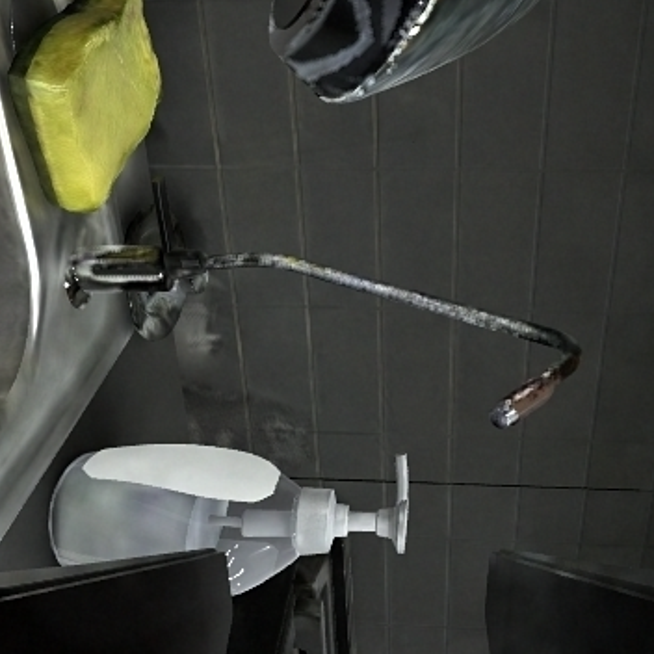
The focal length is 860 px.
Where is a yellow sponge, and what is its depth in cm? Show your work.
Pixel: (99, 47)
Edge pixels: (67, 3), (109, 193)
Span in pixels = sqrt((109 - 67)**2 + (193 - 3)**2) = 195 px
Physical span ~ 9.0 cm
Depth = focal length * physical span / span in pixels = 860 * 9.0 / 195 = 39.7 cm
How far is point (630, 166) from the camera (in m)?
0.51
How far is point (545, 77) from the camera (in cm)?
48.6
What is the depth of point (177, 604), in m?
0.09
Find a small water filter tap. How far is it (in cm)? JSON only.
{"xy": [186, 264], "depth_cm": 41.4}
